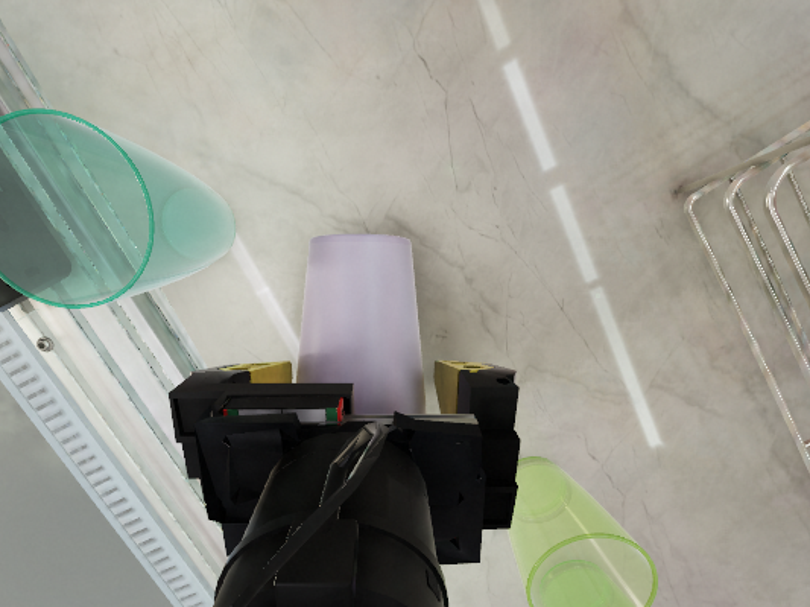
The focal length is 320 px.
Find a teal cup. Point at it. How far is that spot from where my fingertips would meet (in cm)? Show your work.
Where the fingertips would meet: pixel (363, 370), depth ≈ 20.9 cm
Teal cup: pixel (75, 203), depth ≈ 16.8 cm
Forward = object depth − fingertip depth = 16.8 − 20.9 = -4.1 cm
Right of the fingertips ≈ -14.9 cm
Down from the fingertips ≈ -9.6 cm
Straight-line distance = √(forward² + right² + down²) = √((-4.1)² + (-14.9)² + (-9.6)²) = 18.2 cm
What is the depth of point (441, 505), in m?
0.116
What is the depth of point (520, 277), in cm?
22.7
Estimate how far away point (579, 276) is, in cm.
22.6
